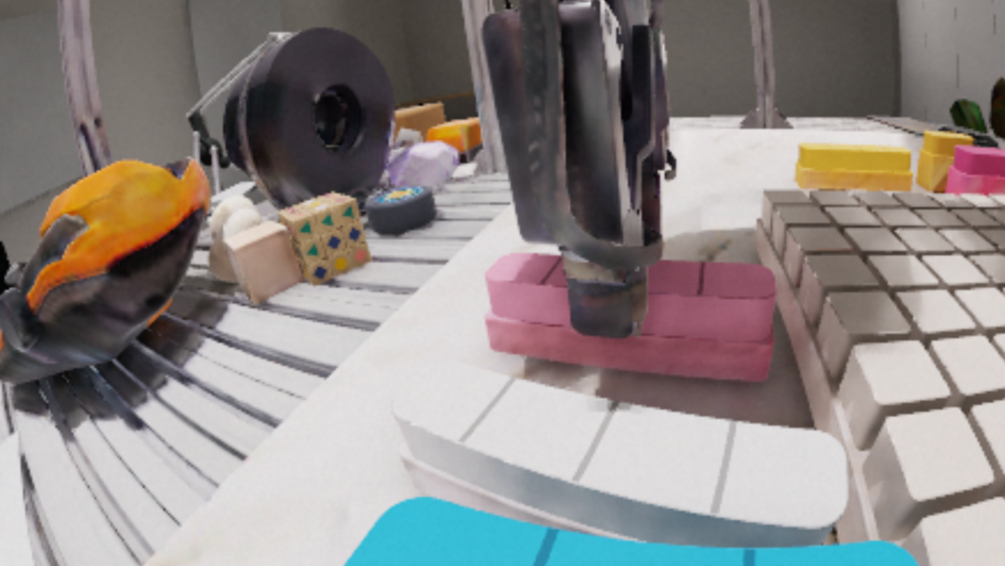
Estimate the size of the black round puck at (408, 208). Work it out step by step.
Real size ~ 6.4 cm
Opposite edges: (368, 216), (434, 203)
Size in pixels = sqrt((434 - 368)**2 + (216 - 203)**2) = 67 px
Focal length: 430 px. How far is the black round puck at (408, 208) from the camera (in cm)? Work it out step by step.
Distance from the camera = focal length * real size / size in pixels = 430 * 6.4 / 67 = 41.1 cm
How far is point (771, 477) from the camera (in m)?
0.075
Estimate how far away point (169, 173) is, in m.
0.232
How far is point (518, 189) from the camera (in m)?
0.103
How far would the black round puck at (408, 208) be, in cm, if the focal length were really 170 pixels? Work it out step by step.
Distance from the camera = focal length * real size / size in pixels = 170 * 6.4 / 67 = 16.2 cm
